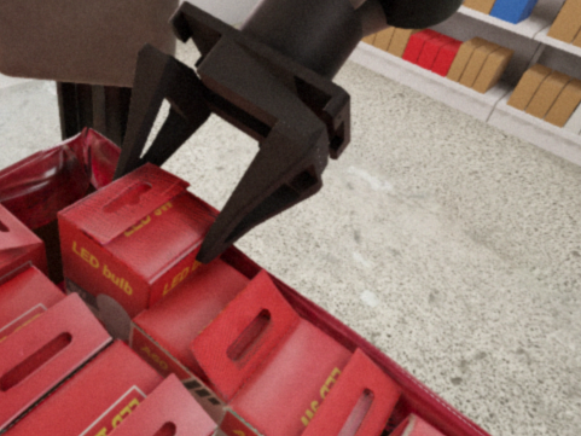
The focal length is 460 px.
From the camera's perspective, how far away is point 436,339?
152.2 centimetres

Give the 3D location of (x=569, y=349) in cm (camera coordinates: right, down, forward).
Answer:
(90.9, 42.9, 163.0)

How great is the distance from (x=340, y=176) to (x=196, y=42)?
6.077 feet

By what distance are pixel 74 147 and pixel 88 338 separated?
136 mm

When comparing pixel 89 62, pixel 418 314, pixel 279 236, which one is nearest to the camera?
pixel 89 62

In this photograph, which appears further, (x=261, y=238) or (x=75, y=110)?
(x=261, y=238)

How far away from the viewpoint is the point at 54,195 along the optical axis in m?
0.259

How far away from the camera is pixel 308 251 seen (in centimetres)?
168.1

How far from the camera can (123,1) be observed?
37.1 centimetres

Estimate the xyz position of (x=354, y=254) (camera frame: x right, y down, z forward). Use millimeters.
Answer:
(229, 130, 1729)

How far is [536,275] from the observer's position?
188.5cm

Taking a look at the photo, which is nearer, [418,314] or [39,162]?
[39,162]

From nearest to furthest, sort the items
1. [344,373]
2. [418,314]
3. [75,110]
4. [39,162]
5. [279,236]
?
[344,373]
[39,162]
[75,110]
[418,314]
[279,236]

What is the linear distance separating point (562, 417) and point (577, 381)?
0.173 m

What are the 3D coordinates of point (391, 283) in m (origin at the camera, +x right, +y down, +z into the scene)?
(0.348, 0.225, 1.664)

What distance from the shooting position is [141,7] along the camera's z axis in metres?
0.378

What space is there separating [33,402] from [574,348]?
1.828m

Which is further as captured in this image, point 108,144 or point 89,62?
point 89,62

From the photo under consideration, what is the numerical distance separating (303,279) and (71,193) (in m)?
1.334

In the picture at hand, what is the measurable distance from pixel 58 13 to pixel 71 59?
0.041m

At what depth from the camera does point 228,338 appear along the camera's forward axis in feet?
0.660

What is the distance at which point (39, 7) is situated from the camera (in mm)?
358

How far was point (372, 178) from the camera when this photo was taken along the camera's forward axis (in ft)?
7.015
